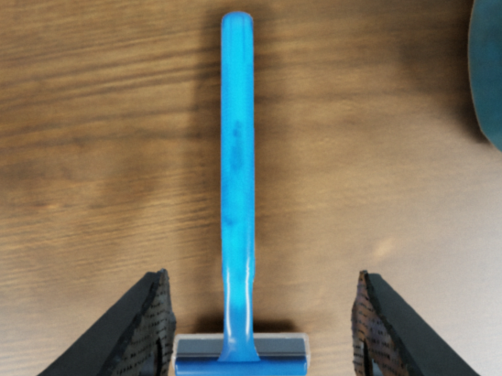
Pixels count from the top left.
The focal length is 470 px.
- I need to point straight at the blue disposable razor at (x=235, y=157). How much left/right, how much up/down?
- Left: 0.8 centimeters, then up: 0.2 centimeters.
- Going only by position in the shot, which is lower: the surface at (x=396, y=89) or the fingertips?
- The fingertips.
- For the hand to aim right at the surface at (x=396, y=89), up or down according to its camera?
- Up.
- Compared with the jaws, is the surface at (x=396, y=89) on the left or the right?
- Right.
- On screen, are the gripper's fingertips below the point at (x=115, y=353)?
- No.
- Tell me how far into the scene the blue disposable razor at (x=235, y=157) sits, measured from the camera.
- 13.8 centimeters.
